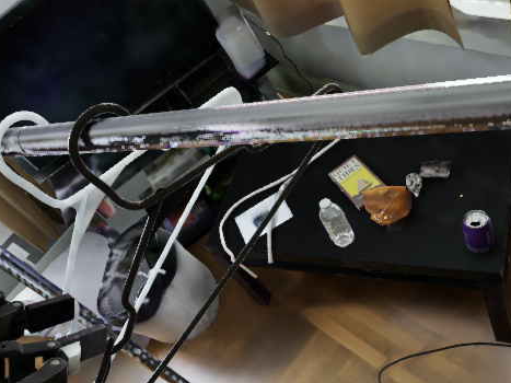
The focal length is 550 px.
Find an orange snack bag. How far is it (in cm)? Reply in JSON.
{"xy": [380, 205], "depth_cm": 156.3}
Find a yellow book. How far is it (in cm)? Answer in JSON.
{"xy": [361, 178], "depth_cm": 171.8}
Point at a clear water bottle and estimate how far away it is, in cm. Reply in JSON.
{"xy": [329, 221], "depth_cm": 152.9}
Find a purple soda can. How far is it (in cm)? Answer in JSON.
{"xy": [484, 240], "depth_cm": 137.2}
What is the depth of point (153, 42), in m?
2.081
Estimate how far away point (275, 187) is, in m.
1.894
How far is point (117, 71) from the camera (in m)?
2.112
